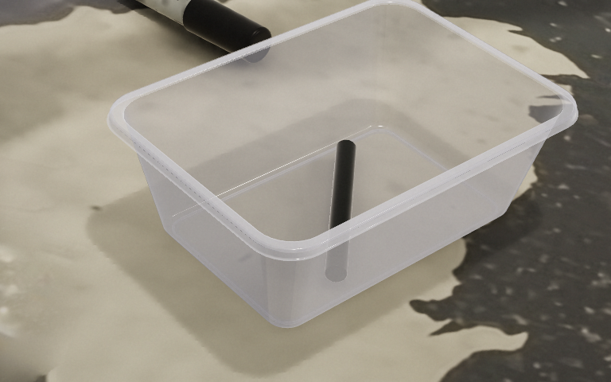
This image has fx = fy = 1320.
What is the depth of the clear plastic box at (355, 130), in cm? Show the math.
Real span ≈ 16.1 cm
Edges: (167, 233), (502, 51)
Apparent span = √((502 - 167)² + (233 - 51)²) = 381 px
Depth = focal length × real span / apparent span = 1320 × 16.1 / 381 = 55.8 cm
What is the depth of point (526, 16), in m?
0.700
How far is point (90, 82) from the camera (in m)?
0.628
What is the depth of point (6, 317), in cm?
49.7
